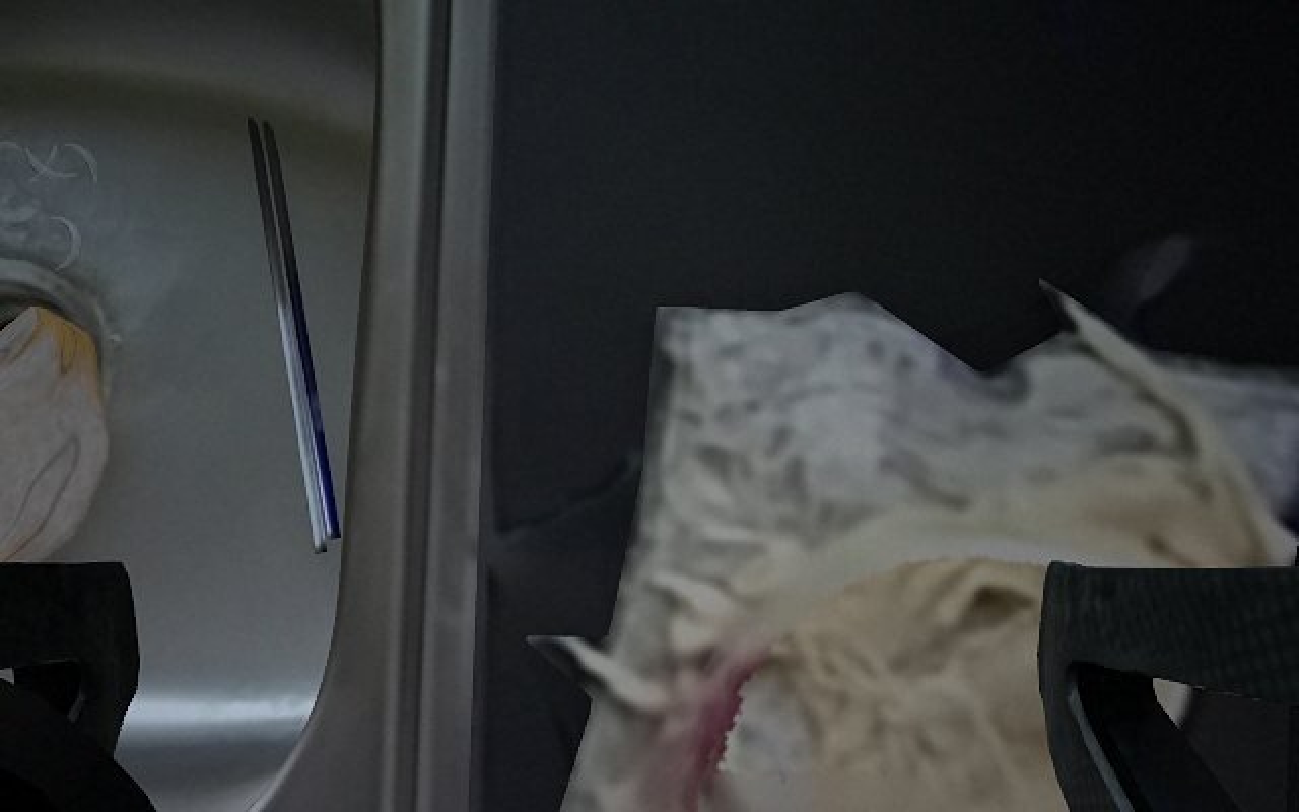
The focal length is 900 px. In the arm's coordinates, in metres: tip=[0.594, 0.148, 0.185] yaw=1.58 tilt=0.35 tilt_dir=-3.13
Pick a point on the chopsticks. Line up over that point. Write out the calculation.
Chopsticks: pixel (281, 289)
Where the gripper would land: (618, 582)
Error right in the image ≈ -0.166 m
Error up in the image ≈ 0.129 m
Image right, in the arm's axes = (cos(yaw), sin(yaw)) = (cos(1.58), sin(1.58)) = (-0.009, 1.000)
Image up, in the arm's axes = (-sin(yaw), cos(yaw)) = (-1.000, -0.009)
Move = error right × image right + error up × image up = -0.166 × (-0.009, 1.000) + 0.129 × (-1.000, -0.009) = (-0.128, -0.167) m
Target = tip + move = (0.594, 0.148) + (-0.128, -0.167) = (0.466, -0.019) m
Length of the move = √((-0.128)² + (-0.167)²) = 0.210 m
Already lined up (within 0.02 m)? 0.210 ≥ 0.02, so no
